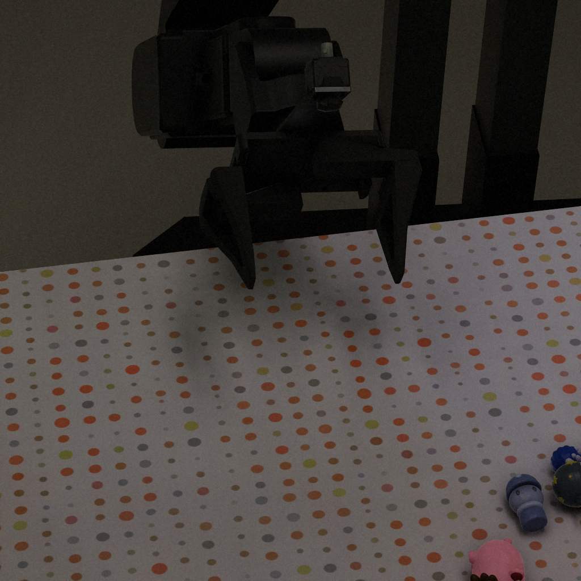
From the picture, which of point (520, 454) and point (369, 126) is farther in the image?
point (369, 126)

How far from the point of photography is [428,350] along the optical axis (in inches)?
57.47

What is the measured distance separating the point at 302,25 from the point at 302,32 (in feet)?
5.25

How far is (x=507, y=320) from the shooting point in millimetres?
1485

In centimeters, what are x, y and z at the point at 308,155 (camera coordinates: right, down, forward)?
(1.3, -9.3, 139.0)

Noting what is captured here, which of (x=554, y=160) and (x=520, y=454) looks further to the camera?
(x=554, y=160)

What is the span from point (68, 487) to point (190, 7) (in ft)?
1.57

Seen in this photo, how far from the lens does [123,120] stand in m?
2.84

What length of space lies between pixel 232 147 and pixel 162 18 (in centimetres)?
108.3

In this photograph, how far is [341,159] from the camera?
1366 mm

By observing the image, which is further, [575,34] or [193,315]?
[575,34]

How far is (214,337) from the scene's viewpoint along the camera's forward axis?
1.46 m

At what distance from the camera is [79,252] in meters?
2.63

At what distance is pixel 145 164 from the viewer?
276.9 centimetres

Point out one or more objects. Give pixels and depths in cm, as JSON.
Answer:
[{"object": "small blue gray figurine", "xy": [533, 518], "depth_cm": 132.4}]

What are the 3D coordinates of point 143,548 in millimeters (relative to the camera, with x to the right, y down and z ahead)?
(-96, 169, 1318)

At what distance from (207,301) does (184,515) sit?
20.8cm

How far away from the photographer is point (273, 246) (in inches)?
60.57
